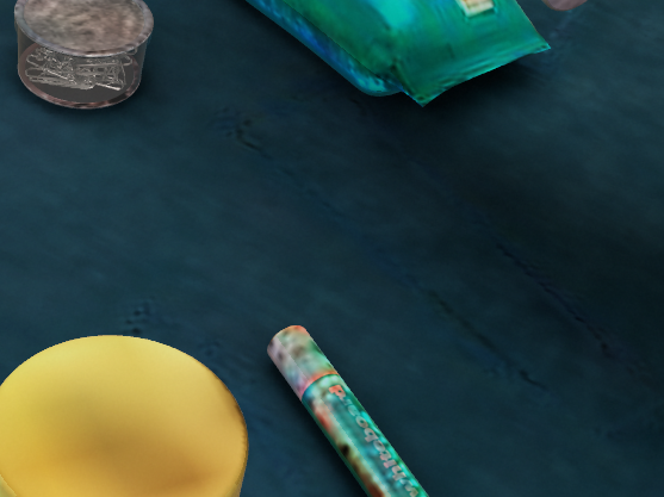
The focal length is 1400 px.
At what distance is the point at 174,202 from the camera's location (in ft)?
1.884

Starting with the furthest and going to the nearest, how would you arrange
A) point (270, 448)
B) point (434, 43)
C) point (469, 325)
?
point (434, 43) > point (469, 325) > point (270, 448)

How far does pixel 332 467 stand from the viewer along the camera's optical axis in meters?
0.488

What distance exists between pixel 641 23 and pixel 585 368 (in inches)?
10.50

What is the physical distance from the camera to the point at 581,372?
547mm

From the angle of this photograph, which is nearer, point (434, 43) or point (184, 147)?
point (184, 147)

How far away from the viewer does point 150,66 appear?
640 millimetres

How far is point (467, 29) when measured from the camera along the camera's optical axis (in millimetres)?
655

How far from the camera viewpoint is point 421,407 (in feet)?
1.697

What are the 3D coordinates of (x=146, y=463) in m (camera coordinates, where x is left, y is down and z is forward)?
(0.028, 0.032, 0.211)

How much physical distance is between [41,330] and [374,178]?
0.172 meters

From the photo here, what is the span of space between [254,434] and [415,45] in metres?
0.221

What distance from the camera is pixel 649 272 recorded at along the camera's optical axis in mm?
599

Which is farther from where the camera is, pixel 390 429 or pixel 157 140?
pixel 157 140

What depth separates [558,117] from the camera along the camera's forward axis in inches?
26.39

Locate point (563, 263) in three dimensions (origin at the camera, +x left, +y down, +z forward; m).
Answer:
(-0.096, 0.006, 0.592)

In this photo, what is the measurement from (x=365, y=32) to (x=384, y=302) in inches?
5.60
